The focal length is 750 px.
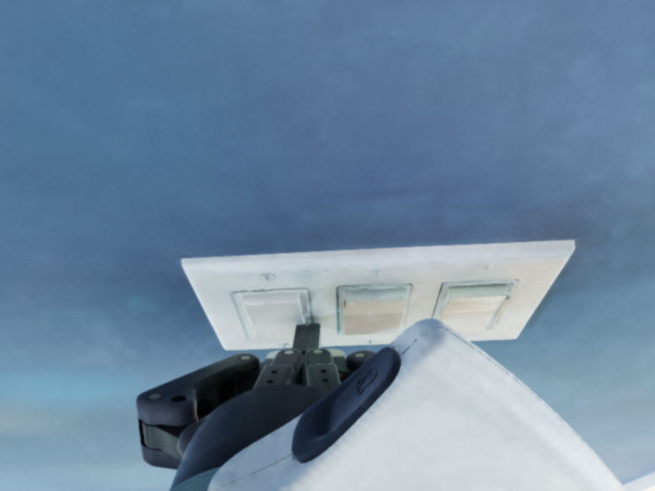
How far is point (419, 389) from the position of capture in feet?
0.502

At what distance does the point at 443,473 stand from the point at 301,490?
0.029m

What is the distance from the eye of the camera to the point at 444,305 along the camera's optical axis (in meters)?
0.347

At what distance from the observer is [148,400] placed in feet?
0.931

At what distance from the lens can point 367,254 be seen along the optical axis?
0.309 metres

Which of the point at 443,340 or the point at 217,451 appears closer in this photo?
the point at 443,340

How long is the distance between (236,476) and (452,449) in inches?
1.91

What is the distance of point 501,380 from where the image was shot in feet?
0.520

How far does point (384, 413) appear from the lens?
152mm

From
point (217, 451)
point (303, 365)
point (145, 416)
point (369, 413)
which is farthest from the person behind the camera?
point (303, 365)

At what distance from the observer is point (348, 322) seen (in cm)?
36.8

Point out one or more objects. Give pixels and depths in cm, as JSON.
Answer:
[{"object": "light switch rocker", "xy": [258, 308], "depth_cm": 33.6}]

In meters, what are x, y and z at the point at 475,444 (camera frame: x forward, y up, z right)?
(0.155, -0.041, 0.030)

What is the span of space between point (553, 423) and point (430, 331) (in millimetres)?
32

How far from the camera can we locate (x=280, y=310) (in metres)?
0.343

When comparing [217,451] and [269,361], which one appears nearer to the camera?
[217,451]

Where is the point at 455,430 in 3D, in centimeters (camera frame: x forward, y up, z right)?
(15.4, -3.8, 2.6)

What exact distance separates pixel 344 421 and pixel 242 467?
30mm
